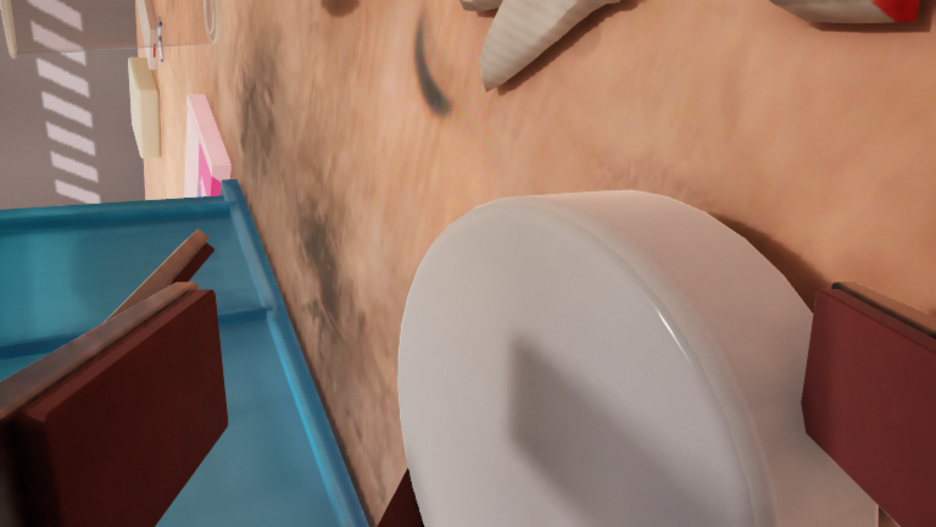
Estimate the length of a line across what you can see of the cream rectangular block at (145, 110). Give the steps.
Actual span ≈ 15.1 cm
Edges: (142, 57), (148, 158)
Span in pixels = √((148 - 142)² + (158 - 57)²) = 101 px
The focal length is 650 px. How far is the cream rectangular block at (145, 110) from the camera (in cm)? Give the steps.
Depth = focal length × actual span / span in pixels = 650 × 15.1 / 101 = 97.2 cm
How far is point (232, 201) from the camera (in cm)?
54.2
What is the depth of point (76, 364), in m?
0.07
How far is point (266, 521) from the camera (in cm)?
37.1
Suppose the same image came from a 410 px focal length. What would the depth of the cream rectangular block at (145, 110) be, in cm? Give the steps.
Depth = focal length × actual span / span in pixels = 410 × 15.1 / 101 = 61.3 cm
